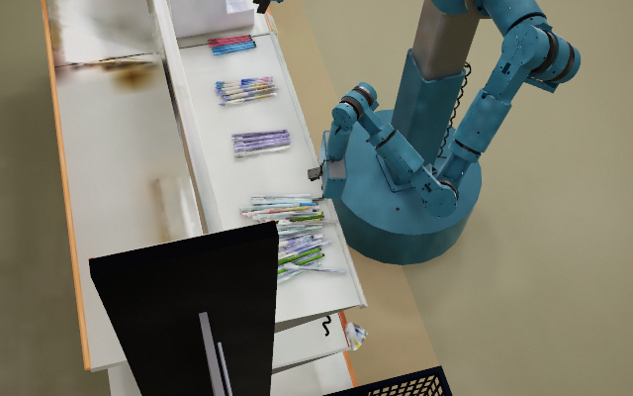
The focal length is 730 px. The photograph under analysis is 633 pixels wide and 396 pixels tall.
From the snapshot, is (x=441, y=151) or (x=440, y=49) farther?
(x=441, y=151)

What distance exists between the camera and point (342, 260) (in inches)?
69.53

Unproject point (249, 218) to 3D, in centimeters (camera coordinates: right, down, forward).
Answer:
(-16.6, 5.1, 181.4)

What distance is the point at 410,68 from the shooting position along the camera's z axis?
2.20 m

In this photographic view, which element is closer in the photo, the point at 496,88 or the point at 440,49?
the point at 496,88

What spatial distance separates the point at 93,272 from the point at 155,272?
3.88 inches

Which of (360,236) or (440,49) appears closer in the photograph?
(440,49)

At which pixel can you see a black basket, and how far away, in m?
[400,381], 2.235 m

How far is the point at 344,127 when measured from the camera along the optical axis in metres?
1.61

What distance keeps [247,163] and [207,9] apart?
19.42 inches

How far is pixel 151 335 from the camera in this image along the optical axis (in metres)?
1.38

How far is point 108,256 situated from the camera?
3.794 feet

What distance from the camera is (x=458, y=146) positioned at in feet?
5.41

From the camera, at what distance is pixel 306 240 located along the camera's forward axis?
5.811 feet

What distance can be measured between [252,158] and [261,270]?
672 millimetres

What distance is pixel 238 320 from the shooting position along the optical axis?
1.44 metres

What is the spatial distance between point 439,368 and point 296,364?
0.54 meters

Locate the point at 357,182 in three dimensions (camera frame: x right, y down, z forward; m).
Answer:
(0.147, -0.055, 2.606)
